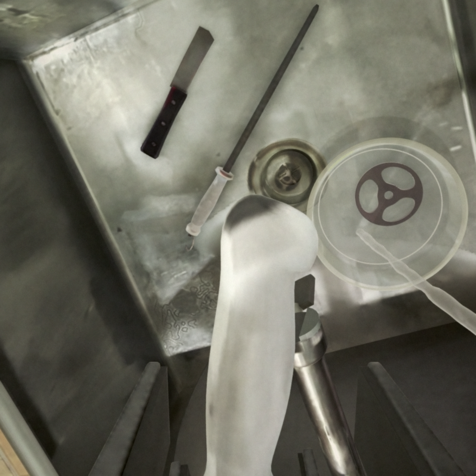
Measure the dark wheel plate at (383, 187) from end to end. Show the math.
Actual span ≈ 9.8 cm
Endpoints: (358, 209), (419, 178)
Span in pixels = √((419 - 358)² + (209 - 178)²) = 68 px
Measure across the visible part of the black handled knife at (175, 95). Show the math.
Actual span ≈ 19.9 cm
Endpoints: (147, 155), (207, 30)
Span in pixels = √((207 - 147)² + (155 - 30)²) = 139 px
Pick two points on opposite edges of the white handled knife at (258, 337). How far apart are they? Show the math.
Actual span ≈ 3.0 cm
Endpoints: (212, 333), (295, 341)
Span in pixels = √((295 - 212)² + (341 - 333)²) = 83 px
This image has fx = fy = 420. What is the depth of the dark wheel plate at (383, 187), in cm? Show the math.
Distance from the camera = focal length × actual span / span in pixels = 420 × 9.8 / 68 = 60.5 cm
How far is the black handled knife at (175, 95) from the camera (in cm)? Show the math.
Distance from the camera = focal length × actual span / span in pixels = 420 × 19.9 / 139 = 60.1 cm
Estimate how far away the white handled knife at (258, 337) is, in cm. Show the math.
Distance from the camera = focal length × actual span / span in pixels = 420 × 3.0 / 83 = 15.2 cm
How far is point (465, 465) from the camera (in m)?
0.464
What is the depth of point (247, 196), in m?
0.145
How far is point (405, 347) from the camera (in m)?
0.684
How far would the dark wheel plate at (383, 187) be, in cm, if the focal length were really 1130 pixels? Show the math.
Distance from the camera = focal length × actual span / span in pixels = 1130 × 9.8 / 68 = 162.9 cm
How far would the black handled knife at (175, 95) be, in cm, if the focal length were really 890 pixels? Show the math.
Distance from the camera = focal length × actual span / span in pixels = 890 × 19.9 / 139 = 127.4 cm
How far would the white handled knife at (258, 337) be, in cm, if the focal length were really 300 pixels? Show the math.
Distance from the camera = focal length × actual span / span in pixels = 300 × 3.0 / 83 = 10.8 cm
